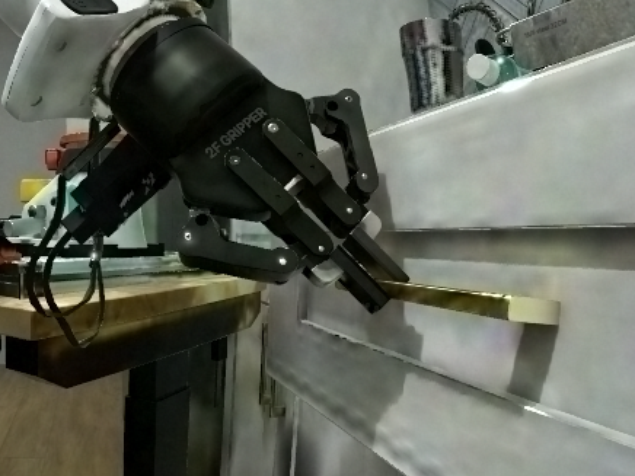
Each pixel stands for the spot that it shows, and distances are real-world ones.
A straight line from the point at (281, 66) to the point at (229, 261) would be 121.6 centimetres long.
The real-world distance between the point at (424, 433) and the point at (472, 272) is approximately 8.2 centimetres.
The point at (472, 272) lies at roughly 25.9 centimetres from the camera.
From the point at (120, 150) to the point at (255, 139) it is 11.2 centimetres.
Behind the point at (513, 159), at a greater camera distance, sits the point at (229, 261), by 4.3 centimetres.
From the viewpoint of this photo, the point at (255, 139) is 28.6 centimetres away.
The camera sees the point at (120, 150) at a depth of 34.5 centimetres.
